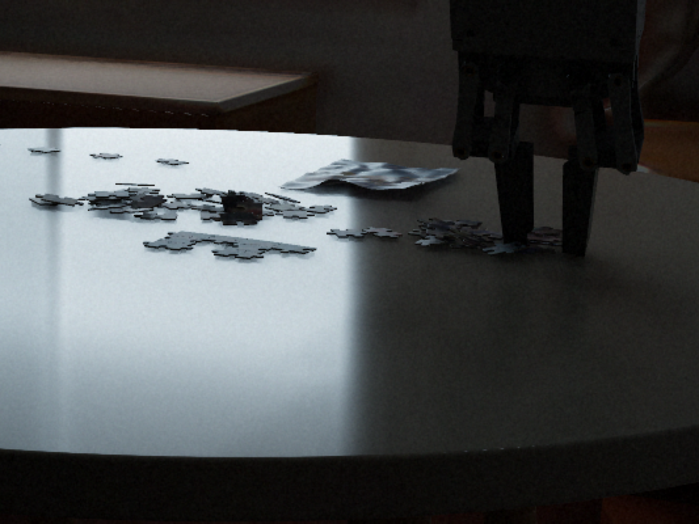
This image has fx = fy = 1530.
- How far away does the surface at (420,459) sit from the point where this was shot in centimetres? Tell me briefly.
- Estimated at 50.1 cm.
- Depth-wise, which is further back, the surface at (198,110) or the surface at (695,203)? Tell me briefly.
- The surface at (198,110) is farther.
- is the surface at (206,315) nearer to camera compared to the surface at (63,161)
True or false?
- True
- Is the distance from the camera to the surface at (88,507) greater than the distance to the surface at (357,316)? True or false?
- False
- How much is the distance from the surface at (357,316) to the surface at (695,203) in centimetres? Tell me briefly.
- About 40.3 cm.
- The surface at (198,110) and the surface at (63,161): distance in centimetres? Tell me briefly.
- Somewhere around 129.8 cm.
